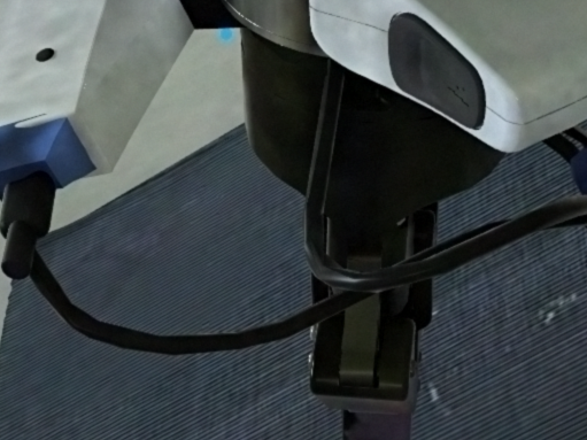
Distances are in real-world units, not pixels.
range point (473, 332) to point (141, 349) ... 11 inches
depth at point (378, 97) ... 23 inches
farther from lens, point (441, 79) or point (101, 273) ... point (101, 273)
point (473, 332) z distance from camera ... 31 inches
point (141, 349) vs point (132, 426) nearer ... point (141, 349)
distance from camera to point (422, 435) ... 30 inches
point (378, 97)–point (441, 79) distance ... 2 inches
